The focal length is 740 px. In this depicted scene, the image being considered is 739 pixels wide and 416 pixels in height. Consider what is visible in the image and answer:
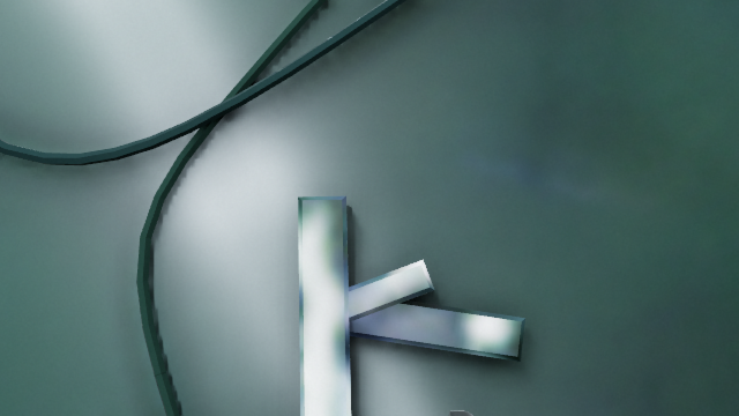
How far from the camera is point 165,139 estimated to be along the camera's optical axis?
141 mm

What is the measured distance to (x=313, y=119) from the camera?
14.7cm

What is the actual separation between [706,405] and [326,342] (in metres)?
0.073

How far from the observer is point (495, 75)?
0.150 meters

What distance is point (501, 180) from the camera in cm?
14.6

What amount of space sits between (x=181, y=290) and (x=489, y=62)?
0.247 feet

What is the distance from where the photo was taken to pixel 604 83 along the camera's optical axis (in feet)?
0.492

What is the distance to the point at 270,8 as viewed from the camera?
0.494 ft

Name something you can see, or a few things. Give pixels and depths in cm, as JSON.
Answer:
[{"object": "dark green cable", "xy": [143, 306], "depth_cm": 13.8}]

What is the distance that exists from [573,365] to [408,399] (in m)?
0.032

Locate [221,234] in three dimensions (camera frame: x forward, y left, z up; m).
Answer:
(0.143, 0.029, -0.005)

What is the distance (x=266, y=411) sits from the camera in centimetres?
13.8

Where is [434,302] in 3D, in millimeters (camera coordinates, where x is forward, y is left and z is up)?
(142, -12, -18)

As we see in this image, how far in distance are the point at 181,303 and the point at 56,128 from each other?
0.140 feet

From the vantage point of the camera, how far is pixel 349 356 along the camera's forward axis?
13.4 cm
